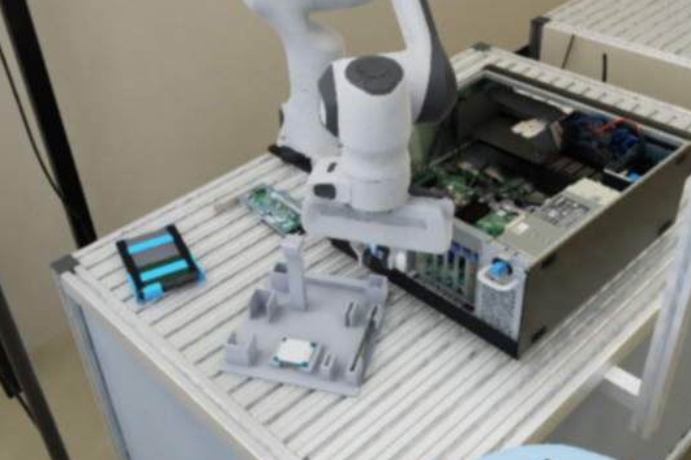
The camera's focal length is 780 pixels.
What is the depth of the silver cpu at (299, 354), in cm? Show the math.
Physical span ~ 5.1 cm
Edge pixels: (279, 347), (311, 358)
Apparent span = sqrt((311 - 279)**2 + (358 - 347)**2) = 34 px
Distance = focal length * physical span / apparent span = 780 * 5.1 / 34 = 117.0 cm
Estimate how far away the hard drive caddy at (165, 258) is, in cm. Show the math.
Physical span ~ 11.1 cm
Edge pixels: (126, 273), (188, 250)
Apparent span = sqrt((188 - 126)**2 + (273 - 250)**2) = 66 px
Distance = focal length * physical span / apparent span = 780 * 11.1 / 66 = 131.2 cm
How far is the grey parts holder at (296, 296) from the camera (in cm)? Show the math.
Physical span ~ 20.7 cm
Edge pixels: (249, 299), (376, 342)
Apparent span = sqrt((376 - 249)**2 + (342 - 299)**2) = 134 px
Distance = focal length * physical span / apparent span = 780 * 20.7 / 134 = 120.5 cm
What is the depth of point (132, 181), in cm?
237.6
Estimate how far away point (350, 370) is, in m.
1.083
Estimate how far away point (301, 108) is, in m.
1.520
